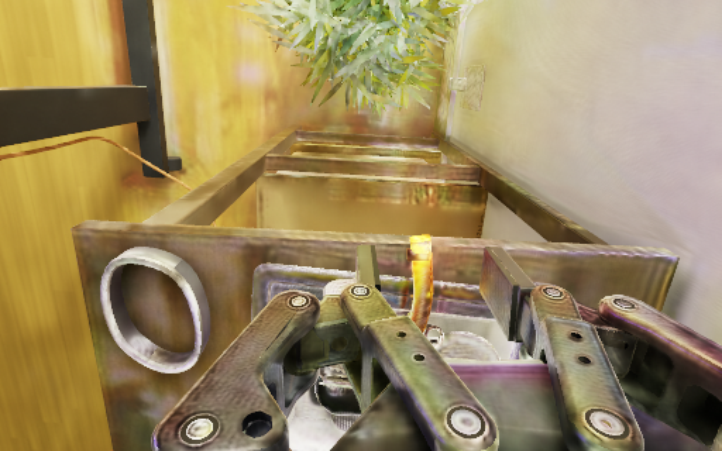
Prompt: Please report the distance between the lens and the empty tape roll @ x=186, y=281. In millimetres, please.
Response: 226 mm

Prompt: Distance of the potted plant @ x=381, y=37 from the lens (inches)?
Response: 20.2 in

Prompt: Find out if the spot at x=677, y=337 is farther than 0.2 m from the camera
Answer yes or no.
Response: No

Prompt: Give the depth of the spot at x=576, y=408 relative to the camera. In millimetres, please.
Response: 76 mm

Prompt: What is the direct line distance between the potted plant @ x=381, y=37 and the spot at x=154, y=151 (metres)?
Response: 0.614 m

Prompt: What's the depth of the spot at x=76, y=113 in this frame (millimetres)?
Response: 635 mm

